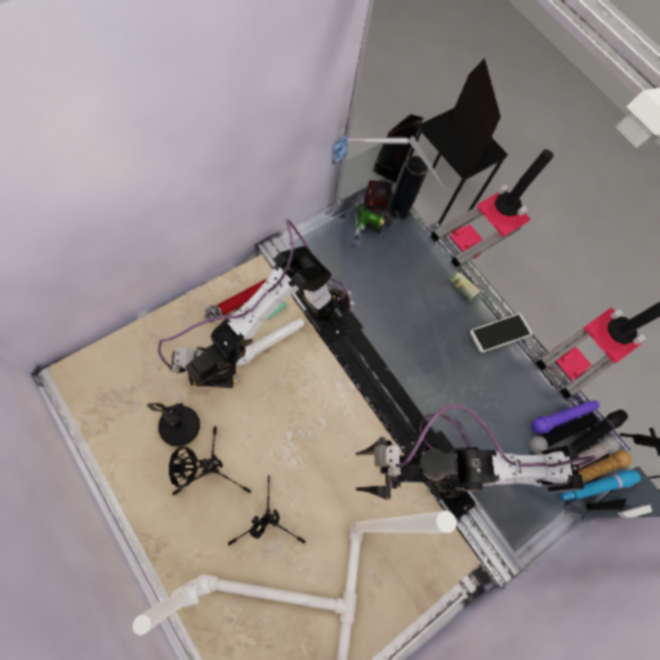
The camera sees the black cylinder at (407, 196) at a depth of 162 centimeters.
The camera sees the white phone at (490, 338) at a depth of 156 centimeters.
The camera is separated from the spot at pixel (642, 138) by 61 centimeters.
From the lens, the white pipe stand at (431, 522) is about 63 centimeters away.
The range from the camera to the blue microphone at (624, 481) is 140 centimeters.
The distance between the lens and the green bottle at (373, 224) is 162 centimeters.
